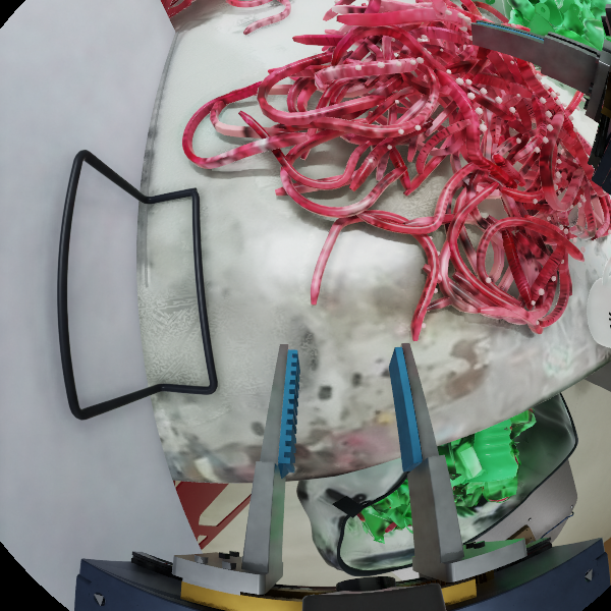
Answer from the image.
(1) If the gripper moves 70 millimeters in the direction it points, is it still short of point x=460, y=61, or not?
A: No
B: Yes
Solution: B
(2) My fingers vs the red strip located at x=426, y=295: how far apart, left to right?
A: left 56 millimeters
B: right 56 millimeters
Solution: B
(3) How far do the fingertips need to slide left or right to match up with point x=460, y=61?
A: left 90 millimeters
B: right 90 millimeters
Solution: B
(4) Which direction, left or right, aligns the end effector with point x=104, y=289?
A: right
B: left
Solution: B
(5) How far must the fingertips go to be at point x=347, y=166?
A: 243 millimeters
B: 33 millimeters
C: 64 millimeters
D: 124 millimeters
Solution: D
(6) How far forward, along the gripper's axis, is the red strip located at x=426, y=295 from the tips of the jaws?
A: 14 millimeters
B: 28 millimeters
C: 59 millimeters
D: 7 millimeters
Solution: C
